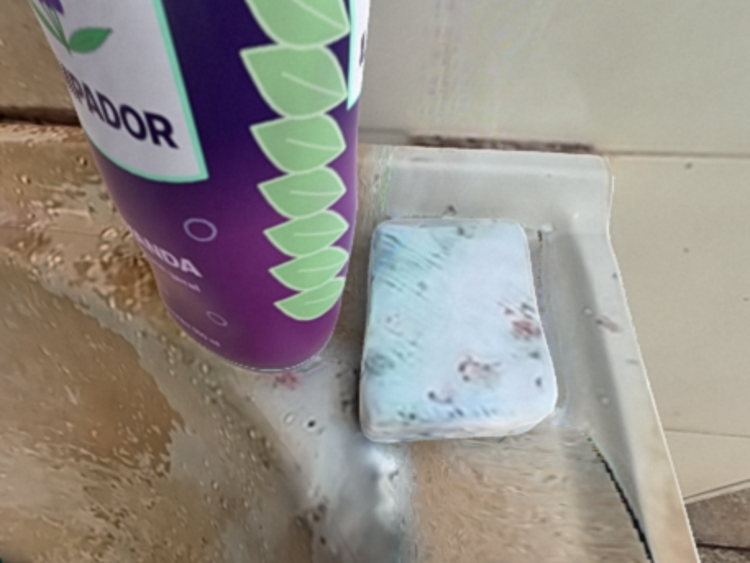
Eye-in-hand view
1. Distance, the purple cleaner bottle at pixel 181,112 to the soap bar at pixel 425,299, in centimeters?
10.1 centimeters
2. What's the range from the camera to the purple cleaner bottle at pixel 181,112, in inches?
3.0 inches
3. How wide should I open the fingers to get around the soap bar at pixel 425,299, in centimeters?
5.6 centimeters
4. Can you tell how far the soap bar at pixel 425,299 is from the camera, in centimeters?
15.5 centimeters
